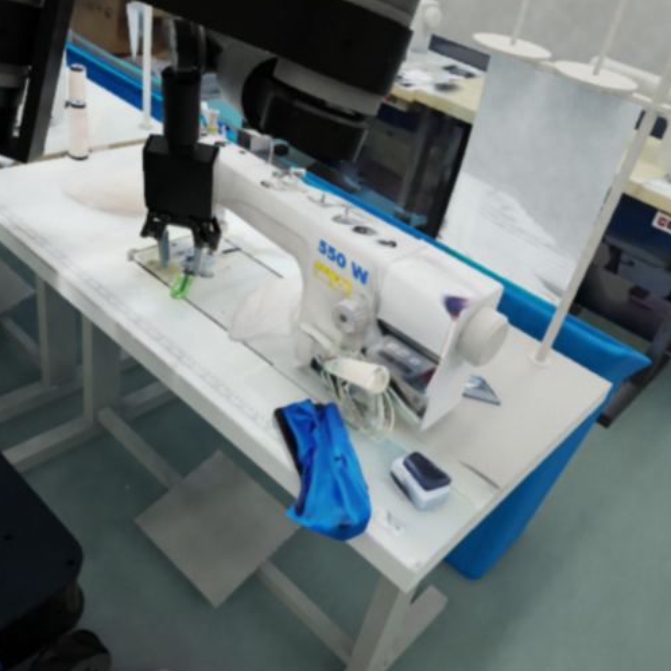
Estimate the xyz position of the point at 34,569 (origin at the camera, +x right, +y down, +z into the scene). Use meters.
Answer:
(-0.511, 0.397, 1.182)

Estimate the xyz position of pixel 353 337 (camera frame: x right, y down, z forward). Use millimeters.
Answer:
(24, 3, 939)

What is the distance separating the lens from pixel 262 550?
1510 mm

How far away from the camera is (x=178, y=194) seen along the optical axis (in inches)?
36.87

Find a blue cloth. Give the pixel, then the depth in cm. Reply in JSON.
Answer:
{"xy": [325, 505], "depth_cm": 79.4}

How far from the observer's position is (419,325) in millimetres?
860

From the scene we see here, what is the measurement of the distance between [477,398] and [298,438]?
0.305 meters

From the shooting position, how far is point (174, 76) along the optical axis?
0.820 meters

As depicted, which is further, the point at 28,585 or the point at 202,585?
the point at 202,585

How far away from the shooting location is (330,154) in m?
0.482

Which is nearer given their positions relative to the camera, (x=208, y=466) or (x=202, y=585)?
(x=202, y=585)

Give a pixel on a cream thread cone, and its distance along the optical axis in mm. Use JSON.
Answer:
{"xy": [372, 379], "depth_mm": 862}

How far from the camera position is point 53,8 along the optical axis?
0.451 metres

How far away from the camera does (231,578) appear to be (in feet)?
4.820

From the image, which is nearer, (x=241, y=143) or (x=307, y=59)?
(x=307, y=59)

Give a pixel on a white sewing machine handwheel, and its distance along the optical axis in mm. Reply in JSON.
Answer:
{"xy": [491, 334], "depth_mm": 829}

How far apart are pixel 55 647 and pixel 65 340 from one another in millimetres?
836

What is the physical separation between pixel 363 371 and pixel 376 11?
0.499 metres

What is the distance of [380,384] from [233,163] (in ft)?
1.304

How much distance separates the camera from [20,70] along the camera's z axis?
480 mm
